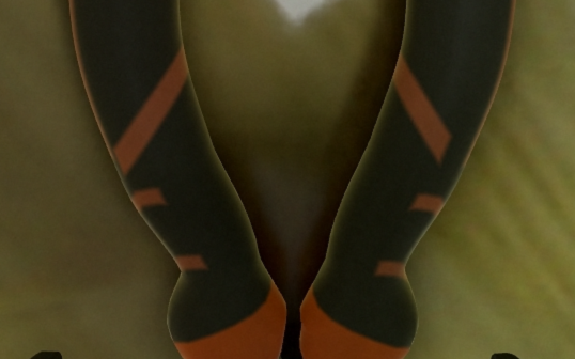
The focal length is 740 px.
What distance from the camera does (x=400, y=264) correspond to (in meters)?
0.119

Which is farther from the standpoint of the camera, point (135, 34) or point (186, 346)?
point (186, 346)

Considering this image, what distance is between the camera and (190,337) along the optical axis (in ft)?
0.416

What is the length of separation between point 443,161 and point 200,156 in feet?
0.118

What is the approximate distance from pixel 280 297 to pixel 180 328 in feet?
0.060

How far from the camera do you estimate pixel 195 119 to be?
0.110 m

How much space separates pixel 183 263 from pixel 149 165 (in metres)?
0.019

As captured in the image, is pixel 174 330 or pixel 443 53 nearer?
pixel 443 53

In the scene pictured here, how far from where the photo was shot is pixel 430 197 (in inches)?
4.38

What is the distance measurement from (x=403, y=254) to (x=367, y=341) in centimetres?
1.9

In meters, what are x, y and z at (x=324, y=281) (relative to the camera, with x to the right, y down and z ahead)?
(0.006, 0.017, 0.125)

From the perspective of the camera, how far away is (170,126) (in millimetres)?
106

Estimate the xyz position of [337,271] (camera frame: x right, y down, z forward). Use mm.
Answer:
(8, 15, 121)

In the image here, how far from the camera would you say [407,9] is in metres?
0.104

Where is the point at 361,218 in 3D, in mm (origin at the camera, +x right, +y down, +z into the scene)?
(12, 6, 115)

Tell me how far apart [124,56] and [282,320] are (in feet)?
0.181

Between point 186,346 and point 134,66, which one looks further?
point 186,346

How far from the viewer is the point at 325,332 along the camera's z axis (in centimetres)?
12.7

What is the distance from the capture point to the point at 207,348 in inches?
5.03

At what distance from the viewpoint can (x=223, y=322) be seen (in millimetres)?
124
